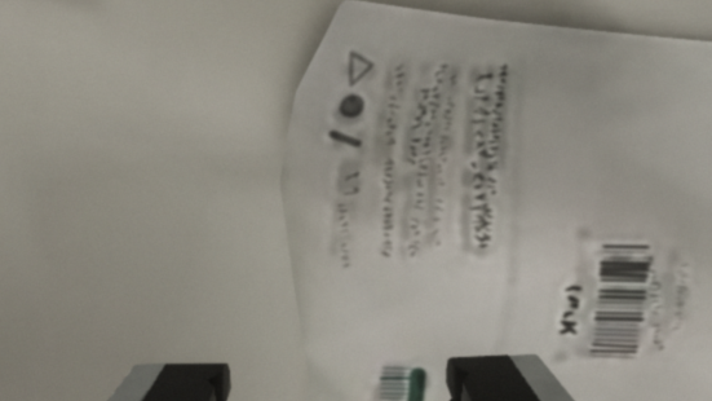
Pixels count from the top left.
<question>Between the spot at pixel (x=135, y=342) and the spot at pixel (x=416, y=340), what's the distance in m?</question>
<answer>About 0.085 m apart.</answer>
<question>So how far away from us is the spot at pixel (x=16, y=348) in this picture in m?</question>
<answer>The depth is 0.158 m.</answer>
<question>What's the camera depth reading for the spot at pixel (x=416, y=340) in m?</question>
<answer>About 0.160 m from the camera.</answer>
